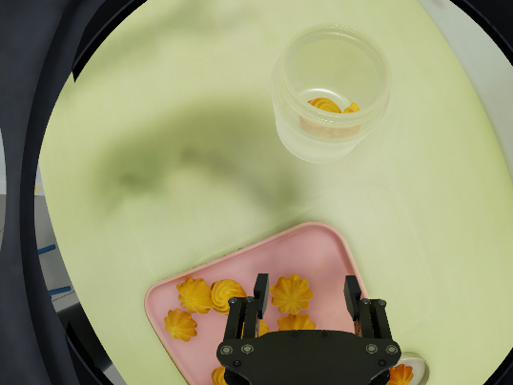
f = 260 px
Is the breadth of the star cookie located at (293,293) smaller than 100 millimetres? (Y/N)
Y
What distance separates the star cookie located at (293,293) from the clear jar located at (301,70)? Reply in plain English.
The segment joining the star cookie located at (293,293) and the clear jar located at (301,70) has a length of 205 millimetres.
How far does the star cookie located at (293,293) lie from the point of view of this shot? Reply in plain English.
Relative to the camera, the star cookie located at (293,293) sits at a depth of 238 millimetres.
